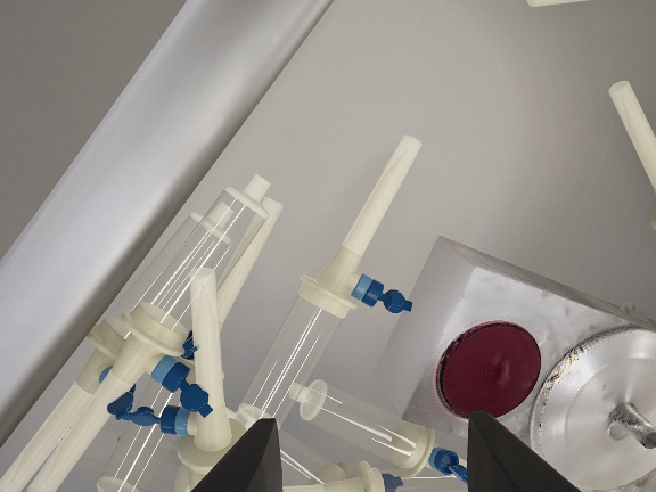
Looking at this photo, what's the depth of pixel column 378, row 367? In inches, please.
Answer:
8.7 inches
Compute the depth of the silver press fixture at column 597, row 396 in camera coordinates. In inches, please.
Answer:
8.1 inches
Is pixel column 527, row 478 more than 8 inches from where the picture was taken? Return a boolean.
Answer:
false
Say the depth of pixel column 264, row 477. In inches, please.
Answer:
3.8 inches
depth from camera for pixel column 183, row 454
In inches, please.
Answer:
7.1 inches
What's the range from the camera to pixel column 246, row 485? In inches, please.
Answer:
3.4 inches
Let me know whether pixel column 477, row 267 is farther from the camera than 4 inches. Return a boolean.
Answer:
true
